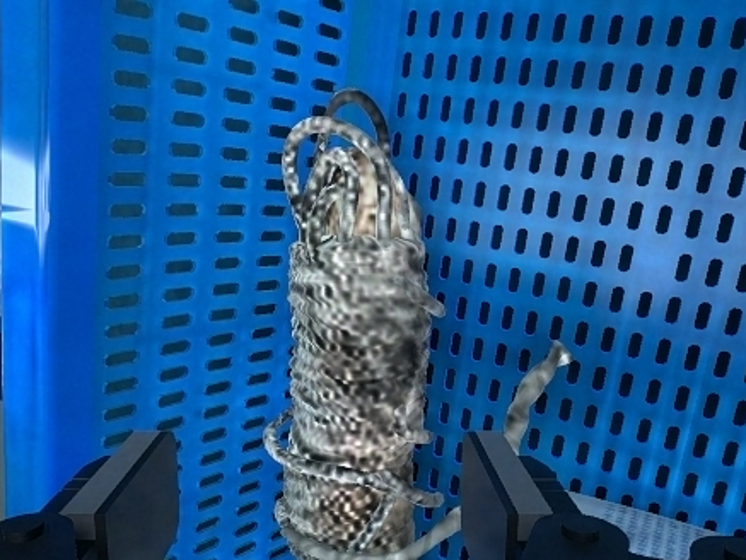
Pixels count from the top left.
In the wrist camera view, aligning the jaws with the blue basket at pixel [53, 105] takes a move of 6 cm to the left and 7 cm up.
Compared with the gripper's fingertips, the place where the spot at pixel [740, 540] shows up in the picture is lower.
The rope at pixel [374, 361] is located 7 cm from the end effector's fingertips.
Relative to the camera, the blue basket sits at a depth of 15 cm.
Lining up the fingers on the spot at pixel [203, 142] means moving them 3 cm to the left and 7 cm up.
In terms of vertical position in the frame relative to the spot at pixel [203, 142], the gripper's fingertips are further down.
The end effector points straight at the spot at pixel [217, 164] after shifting 3 cm to the left and 6 cm up.
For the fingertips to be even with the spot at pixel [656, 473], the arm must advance 6 cm.
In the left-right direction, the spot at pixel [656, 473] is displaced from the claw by 9 cm to the right.
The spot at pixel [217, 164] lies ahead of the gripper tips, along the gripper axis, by 7 cm.
